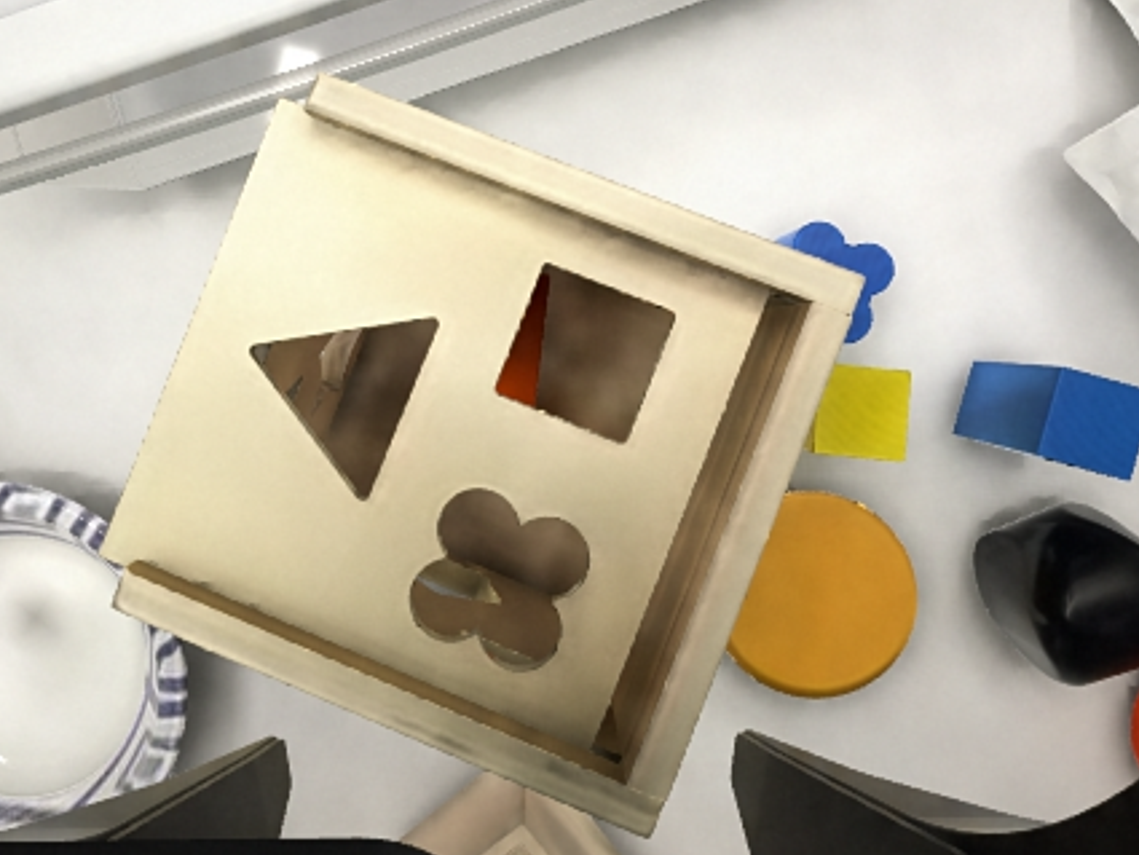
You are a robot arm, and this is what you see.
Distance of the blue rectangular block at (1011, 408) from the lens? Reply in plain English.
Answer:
The blue rectangular block at (1011, 408) sits 30 cm from the camera.
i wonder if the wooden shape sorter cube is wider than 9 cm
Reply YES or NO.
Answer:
YES
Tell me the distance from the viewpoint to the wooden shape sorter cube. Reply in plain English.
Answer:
The distance between the camera and the wooden shape sorter cube comes out to 22 cm.
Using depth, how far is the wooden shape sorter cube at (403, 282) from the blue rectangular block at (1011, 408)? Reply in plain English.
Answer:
The distance separating the wooden shape sorter cube at (403, 282) and the blue rectangular block at (1011, 408) is roughly 22 cm.
